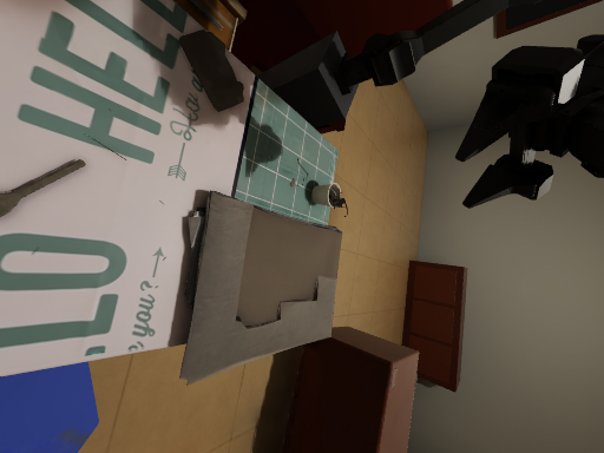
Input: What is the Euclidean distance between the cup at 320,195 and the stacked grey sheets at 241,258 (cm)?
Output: 22.4 centimeters
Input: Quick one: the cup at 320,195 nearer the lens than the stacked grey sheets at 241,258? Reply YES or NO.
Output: NO
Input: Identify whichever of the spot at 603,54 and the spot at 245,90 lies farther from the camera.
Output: the spot at 245,90
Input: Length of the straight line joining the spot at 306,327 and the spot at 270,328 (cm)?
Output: 10.1 centimeters
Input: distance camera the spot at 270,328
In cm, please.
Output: 40.5 centimeters
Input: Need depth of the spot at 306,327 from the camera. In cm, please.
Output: 48.0 centimeters
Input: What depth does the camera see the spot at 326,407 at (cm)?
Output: 121.1 centimeters
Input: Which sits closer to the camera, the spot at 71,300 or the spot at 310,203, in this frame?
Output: the spot at 71,300
